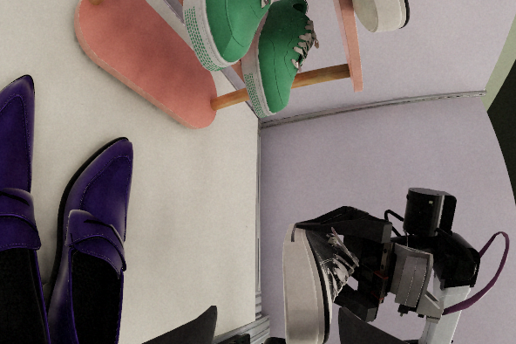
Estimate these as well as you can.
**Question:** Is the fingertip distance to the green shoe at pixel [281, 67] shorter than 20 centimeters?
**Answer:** no

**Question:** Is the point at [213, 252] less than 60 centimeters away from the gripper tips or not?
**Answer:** yes

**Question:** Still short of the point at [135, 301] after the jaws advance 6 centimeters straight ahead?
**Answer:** yes

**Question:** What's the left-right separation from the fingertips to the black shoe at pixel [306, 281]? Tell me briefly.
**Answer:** 2 centimeters to the right, roughly.

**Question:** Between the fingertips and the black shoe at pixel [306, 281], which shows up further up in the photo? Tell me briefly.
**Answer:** In the photo, the black shoe at pixel [306, 281] appears further up.

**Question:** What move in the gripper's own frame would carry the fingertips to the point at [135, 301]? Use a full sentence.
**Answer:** Shift 22 centimeters to the left, 6 centimeters down and 15 centimeters forward.

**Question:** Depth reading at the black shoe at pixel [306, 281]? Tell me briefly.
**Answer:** About 18 centimeters.

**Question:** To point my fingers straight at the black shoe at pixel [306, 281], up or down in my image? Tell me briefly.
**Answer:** Up, in the camera frame.

